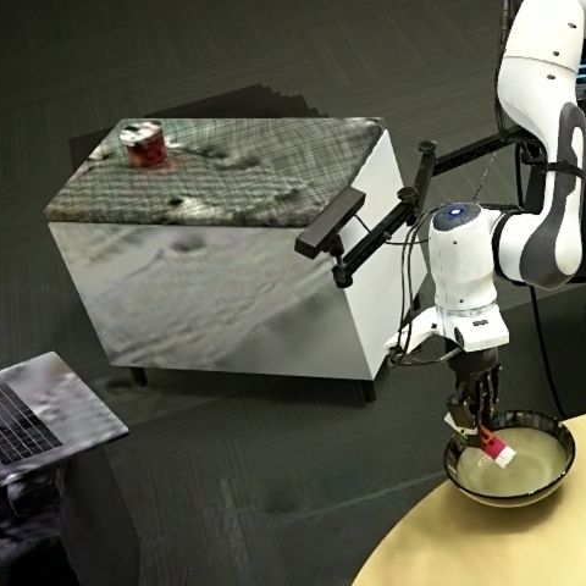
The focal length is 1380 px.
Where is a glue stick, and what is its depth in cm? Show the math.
Location: (493, 444)
Edges: (482, 438), (510, 460)
Apparent size = √((510 - 482)² + (460 - 438)²) = 36 px
True size ≈ 5.2 cm
Distance = focal length · true size / apparent size = 1380 · 5.2 / 36 = 199.3 cm
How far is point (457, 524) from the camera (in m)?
2.057
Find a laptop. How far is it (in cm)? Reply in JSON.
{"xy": [15, 441], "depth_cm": 265.9}
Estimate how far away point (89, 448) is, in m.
2.609
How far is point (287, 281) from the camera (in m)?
3.328
